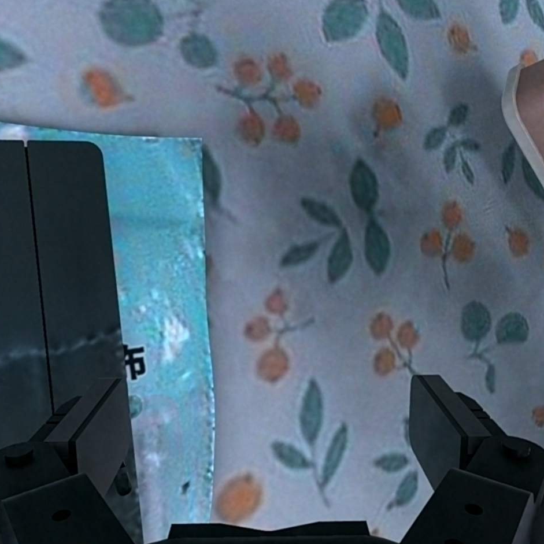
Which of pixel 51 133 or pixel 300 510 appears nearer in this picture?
pixel 51 133

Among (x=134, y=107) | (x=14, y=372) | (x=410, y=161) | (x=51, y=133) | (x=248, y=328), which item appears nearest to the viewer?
(x=14, y=372)

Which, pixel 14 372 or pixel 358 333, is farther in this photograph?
pixel 358 333

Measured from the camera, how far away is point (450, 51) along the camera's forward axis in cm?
37.4

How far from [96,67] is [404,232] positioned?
0.216m

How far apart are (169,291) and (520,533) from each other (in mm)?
219

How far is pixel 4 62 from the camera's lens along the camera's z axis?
249 mm

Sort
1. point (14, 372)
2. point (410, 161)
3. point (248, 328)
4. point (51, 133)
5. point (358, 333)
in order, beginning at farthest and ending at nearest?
point (410, 161), point (358, 333), point (248, 328), point (51, 133), point (14, 372)

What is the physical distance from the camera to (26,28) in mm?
253

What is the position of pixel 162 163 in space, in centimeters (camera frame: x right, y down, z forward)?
(-5.7, -5.6, 26.5)

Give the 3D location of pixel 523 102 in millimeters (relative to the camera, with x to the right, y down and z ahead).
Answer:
(134, -90, 266)

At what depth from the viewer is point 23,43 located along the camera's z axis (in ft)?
0.829

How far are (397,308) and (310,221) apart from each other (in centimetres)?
8.8

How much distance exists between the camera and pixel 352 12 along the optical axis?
0.337m

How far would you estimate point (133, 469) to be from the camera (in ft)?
0.750

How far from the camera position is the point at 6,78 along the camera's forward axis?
249 millimetres

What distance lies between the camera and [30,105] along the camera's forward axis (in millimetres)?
253

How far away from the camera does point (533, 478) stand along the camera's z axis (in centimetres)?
8.9

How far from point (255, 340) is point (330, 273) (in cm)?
6.5

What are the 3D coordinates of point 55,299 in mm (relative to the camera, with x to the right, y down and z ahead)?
(-92, 12, 218)

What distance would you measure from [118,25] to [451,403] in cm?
25.6

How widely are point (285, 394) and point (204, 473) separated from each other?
66mm

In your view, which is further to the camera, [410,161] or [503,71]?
[503,71]
